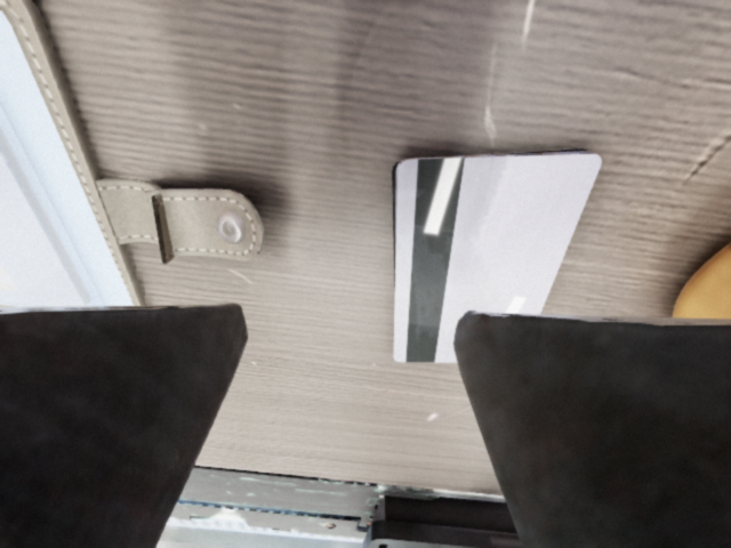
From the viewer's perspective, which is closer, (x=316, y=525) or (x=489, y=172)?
(x=489, y=172)

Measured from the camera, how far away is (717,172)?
8.5 centimetres

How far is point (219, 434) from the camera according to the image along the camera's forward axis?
185 mm

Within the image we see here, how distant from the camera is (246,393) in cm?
15.8

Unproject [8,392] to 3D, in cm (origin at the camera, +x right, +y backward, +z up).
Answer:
(-3.5, -2.9, -1.1)

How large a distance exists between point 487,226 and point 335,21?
0.066 meters

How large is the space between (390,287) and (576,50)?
82 millimetres

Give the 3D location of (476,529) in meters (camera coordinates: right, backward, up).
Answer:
(0.082, -0.222, -0.187)

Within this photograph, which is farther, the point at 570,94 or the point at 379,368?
the point at 379,368

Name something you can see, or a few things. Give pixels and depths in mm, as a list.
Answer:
- silver credit card (451, 236): 95 mm

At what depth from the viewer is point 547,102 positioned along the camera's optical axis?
0.076 m

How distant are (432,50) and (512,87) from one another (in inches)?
0.86

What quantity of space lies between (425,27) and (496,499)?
0.956 feet

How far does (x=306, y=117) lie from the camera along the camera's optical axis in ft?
0.264

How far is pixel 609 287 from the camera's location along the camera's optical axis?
109 mm

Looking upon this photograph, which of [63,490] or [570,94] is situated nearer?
[63,490]

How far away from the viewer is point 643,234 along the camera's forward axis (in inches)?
3.81

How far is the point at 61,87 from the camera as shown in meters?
0.076
